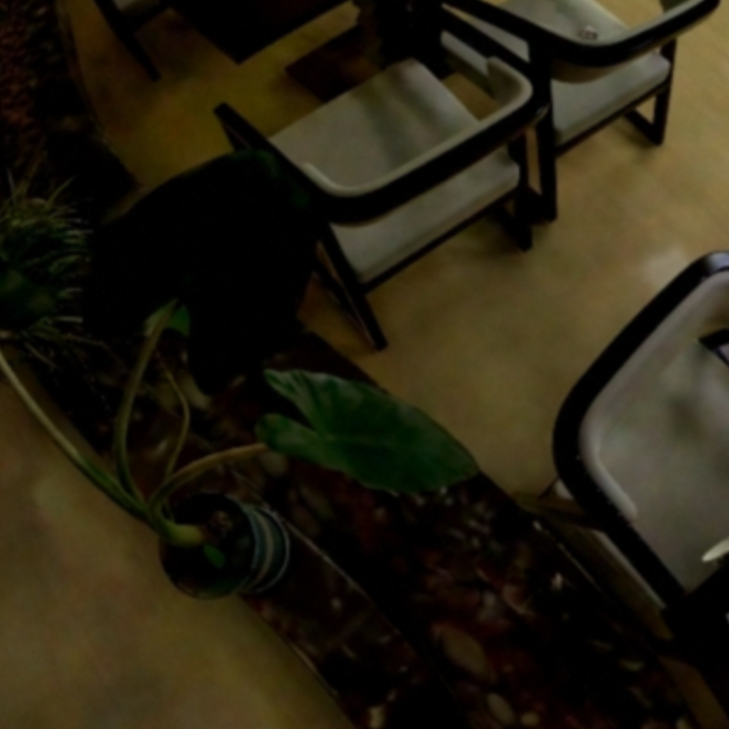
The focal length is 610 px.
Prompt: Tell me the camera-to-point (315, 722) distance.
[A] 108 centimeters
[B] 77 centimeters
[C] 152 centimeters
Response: C

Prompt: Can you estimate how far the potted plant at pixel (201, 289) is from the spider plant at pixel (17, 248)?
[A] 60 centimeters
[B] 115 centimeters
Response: B

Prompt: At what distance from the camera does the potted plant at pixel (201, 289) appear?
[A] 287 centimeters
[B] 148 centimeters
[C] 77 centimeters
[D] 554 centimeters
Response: C

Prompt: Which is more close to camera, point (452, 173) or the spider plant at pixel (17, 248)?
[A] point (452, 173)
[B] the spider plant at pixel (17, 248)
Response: A

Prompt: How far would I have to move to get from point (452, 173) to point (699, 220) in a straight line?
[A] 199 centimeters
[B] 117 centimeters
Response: B

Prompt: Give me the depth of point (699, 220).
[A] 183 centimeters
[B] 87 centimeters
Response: A

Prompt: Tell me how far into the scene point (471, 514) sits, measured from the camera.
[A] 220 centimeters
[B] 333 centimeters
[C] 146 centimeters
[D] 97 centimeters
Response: C

